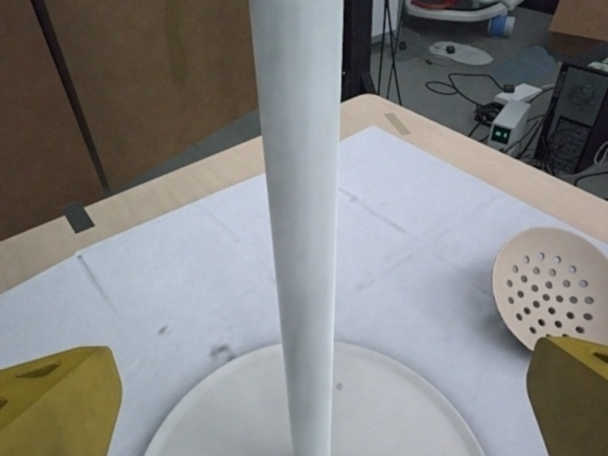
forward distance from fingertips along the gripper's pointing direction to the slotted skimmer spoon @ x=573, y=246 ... 25.2 cm
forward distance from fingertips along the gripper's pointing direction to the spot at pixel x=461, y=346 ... 19.9 cm
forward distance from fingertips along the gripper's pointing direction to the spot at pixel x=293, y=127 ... 3.2 cm
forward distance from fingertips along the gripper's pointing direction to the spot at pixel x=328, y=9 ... 2.9 cm
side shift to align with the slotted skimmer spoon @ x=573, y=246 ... Right by 20.8 cm
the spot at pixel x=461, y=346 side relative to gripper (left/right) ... Right
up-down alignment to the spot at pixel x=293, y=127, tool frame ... Up by 3.7 cm
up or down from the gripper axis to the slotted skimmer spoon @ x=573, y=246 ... Down
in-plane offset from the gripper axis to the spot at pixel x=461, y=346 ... Right by 11.4 cm, down by 18.6 cm
